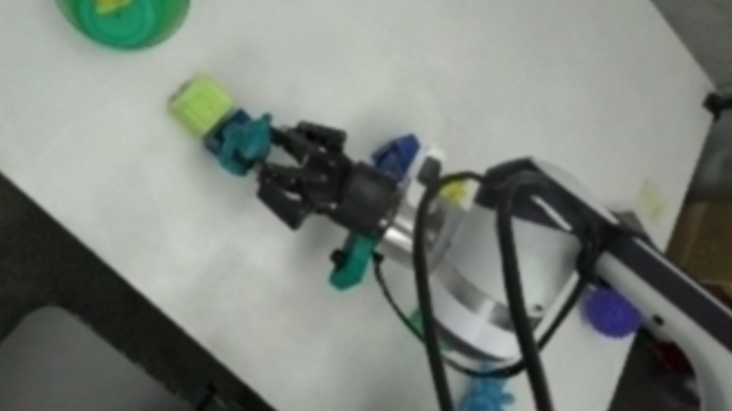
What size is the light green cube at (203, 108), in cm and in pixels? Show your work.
True size ≈ 5.3 cm
Edge pixels: (185, 90), (216, 121)
Size in the image = √((216 - 185)² + (121 - 90)²) = 44 px
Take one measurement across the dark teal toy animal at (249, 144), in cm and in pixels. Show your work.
True size ≈ 5.2 cm
Edge pixels: (223, 143), (269, 146)
Size in the image = √((269 - 223)² + (146 - 143)²) = 46 px
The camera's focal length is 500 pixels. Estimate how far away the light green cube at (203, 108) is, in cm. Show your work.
Distance from the camera = focal length × true size / size in the image = 500 × 5.3 / 44 = 60.2 cm
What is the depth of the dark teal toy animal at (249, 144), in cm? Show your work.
Distance from the camera = focal length × true size / size in the image = 500 × 5.2 / 46 = 56.5 cm
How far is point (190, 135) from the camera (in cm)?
66.7
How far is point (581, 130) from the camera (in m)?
1.009
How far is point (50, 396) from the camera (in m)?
0.457
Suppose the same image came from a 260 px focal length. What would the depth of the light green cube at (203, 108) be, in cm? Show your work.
Distance from the camera = focal length × true size / size in the image = 260 × 5.3 / 44 = 31.3 cm
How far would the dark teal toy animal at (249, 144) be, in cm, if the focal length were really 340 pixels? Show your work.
Distance from the camera = focal length × true size / size in the image = 340 × 5.2 / 46 = 38.4 cm
